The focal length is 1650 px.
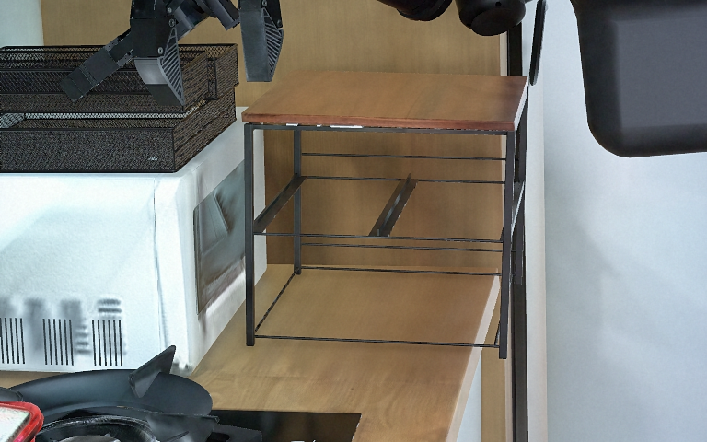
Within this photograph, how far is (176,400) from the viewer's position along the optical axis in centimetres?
158.8

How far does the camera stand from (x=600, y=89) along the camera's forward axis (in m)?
1.445

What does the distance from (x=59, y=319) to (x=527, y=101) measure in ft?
2.123

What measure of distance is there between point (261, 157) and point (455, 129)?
1.306 ft

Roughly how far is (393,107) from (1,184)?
0.437 m

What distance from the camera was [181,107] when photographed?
1.742 metres

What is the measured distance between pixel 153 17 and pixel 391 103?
0.611 metres

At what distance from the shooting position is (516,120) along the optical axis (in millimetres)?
1810

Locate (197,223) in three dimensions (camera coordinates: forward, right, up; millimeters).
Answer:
(1774, -167, -2)

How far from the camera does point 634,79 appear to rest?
4.690ft

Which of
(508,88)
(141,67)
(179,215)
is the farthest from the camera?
(508,88)

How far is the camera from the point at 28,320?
1.784 metres

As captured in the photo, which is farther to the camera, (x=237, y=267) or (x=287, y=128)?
(x=237, y=267)

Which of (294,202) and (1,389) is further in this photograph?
(294,202)

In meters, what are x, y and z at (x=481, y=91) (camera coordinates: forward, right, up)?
(1.944, 0.151, 0.152)

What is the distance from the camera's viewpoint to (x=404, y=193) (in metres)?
2.021

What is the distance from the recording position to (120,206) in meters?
1.732
